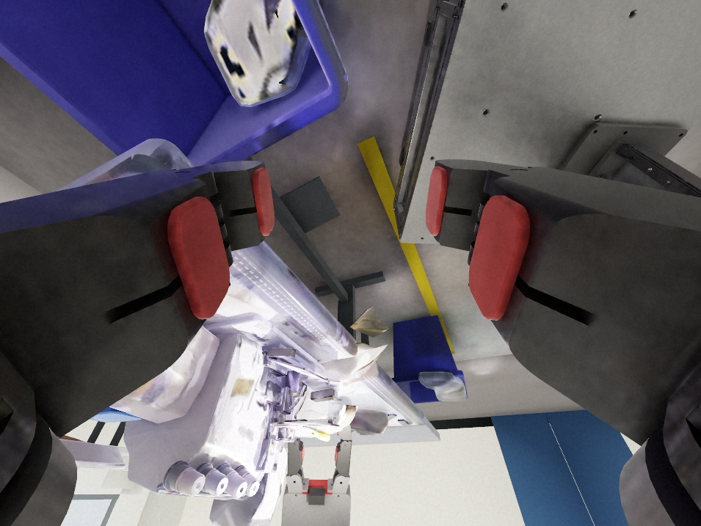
Between point (564,389) and point (376,251), the object deeper in the scene is point (376,251).
In this image, the depth of point (289,109) is roughly 48.3 cm.
The scene depth at point (611,67) is 46.0 cm.
